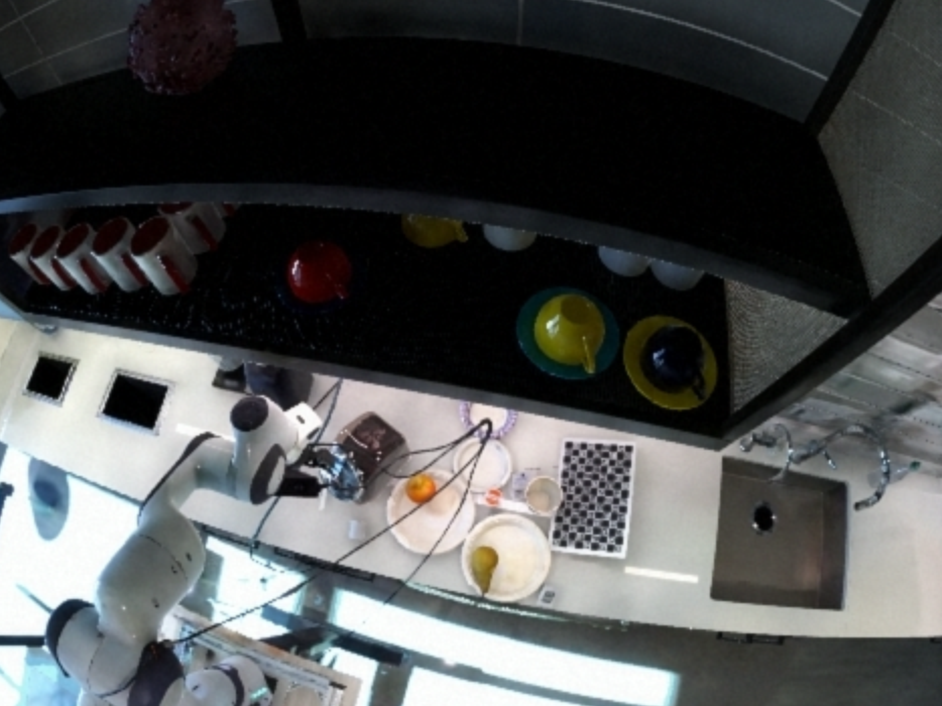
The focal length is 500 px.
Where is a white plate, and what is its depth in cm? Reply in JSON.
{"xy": [515, 543], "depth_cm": 121.2}
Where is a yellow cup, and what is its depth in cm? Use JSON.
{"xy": [575, 331], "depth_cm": 59.6}
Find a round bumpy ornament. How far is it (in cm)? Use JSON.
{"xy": [188, 61], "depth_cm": 38.7}
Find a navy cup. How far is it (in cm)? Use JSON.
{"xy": [678, 354], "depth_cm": 57.6}
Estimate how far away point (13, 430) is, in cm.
138.4
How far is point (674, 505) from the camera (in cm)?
122.5
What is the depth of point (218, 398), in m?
1.384
